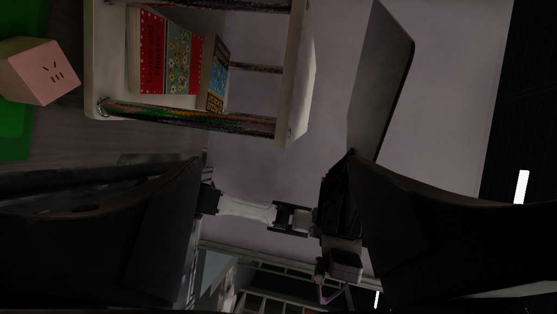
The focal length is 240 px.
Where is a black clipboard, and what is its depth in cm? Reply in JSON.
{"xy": [372, 113], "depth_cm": 25.1}
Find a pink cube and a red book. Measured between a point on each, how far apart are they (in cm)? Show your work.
Pink cube: at (24, 63), depth ≈ 26.5 cm
Red book: at (174, 58), depth ≈ 47.8 cm
Offset across the image ≈ 11.8 cm
Depth offset = 47.8 − 26.5 = 21.3 cm
Straight-line distance = √(offset across the image² + depth offset²) = √(11.8² + 21.3²) = 24.4 cm
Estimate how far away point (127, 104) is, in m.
0.351
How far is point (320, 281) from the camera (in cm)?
33.6
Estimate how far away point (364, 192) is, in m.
0.126
